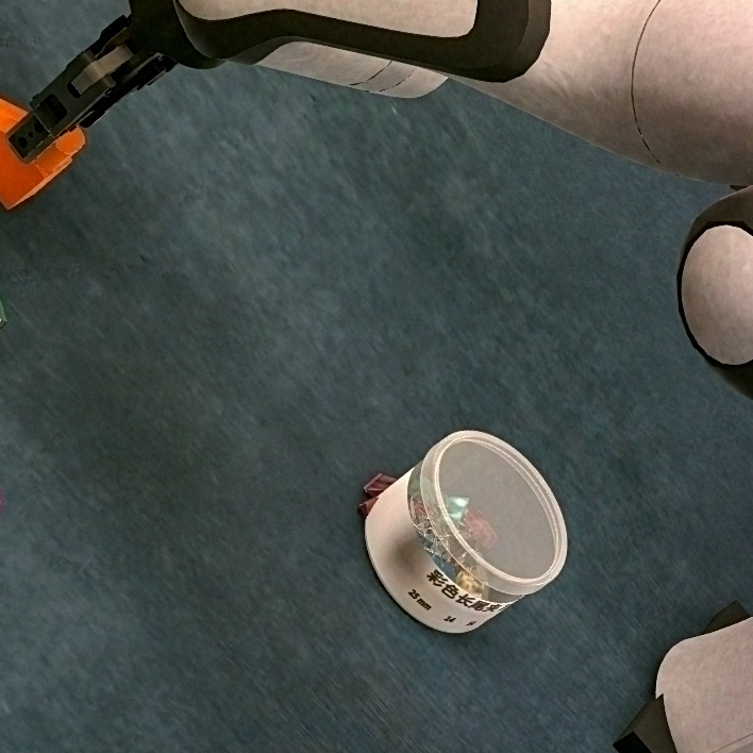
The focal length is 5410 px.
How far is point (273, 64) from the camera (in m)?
2.860
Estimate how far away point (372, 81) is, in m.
2.892
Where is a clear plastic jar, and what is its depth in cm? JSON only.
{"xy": [449, 591], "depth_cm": 316.0}
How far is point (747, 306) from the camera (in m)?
2.555
